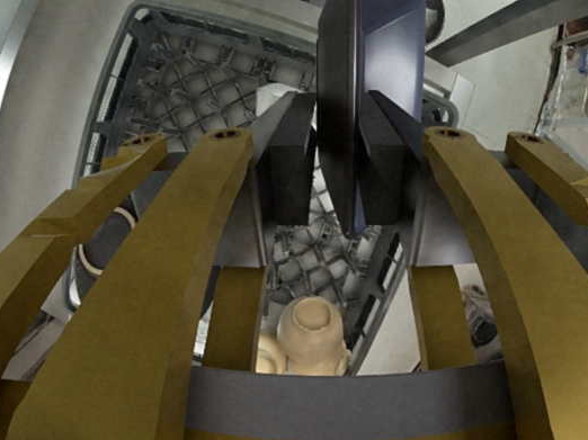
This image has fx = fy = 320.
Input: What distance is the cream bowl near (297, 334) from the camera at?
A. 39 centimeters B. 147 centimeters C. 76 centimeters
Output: A
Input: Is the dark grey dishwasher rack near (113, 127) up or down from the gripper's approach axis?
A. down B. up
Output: A
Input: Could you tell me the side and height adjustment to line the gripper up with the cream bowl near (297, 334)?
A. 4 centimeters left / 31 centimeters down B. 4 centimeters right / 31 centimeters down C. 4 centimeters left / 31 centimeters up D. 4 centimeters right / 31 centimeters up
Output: A
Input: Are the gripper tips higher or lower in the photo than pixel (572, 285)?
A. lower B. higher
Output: B
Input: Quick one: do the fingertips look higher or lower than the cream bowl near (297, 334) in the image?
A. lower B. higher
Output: B
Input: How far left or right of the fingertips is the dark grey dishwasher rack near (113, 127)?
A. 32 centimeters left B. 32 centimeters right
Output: A
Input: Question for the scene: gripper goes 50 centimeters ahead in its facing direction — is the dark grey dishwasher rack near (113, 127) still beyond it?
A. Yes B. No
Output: B
